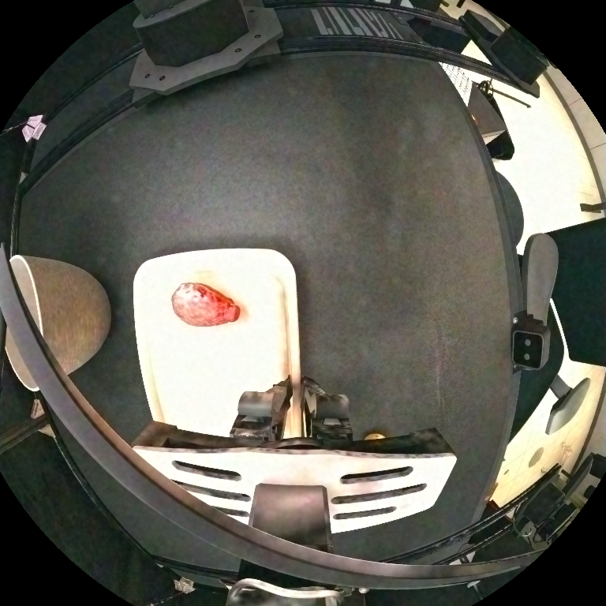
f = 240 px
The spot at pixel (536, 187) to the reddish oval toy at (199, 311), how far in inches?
77.4 inches.
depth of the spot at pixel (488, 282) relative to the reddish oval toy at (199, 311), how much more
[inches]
2.0 inches.
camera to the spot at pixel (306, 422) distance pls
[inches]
5.9 inches.
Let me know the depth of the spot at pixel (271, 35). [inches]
5.8 inches.
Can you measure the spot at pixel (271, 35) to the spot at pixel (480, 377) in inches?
18.5 inches.
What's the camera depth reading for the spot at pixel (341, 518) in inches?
3.1 inches.
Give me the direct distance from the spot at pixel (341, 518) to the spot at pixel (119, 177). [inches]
14.3 inches.
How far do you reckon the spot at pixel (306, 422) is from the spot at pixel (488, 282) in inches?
9.2 inches.
